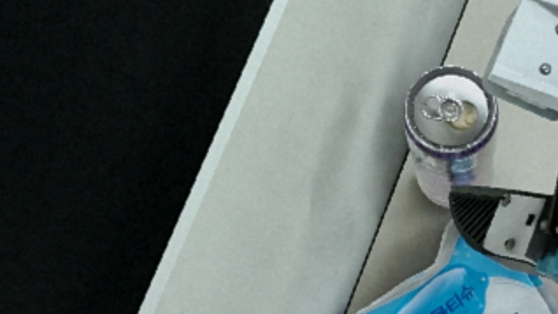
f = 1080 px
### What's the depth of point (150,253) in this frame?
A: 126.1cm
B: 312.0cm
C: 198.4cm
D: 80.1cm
A

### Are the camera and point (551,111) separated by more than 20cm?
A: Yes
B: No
A

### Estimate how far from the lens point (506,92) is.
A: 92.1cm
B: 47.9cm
B

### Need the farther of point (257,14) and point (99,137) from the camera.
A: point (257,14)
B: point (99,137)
A

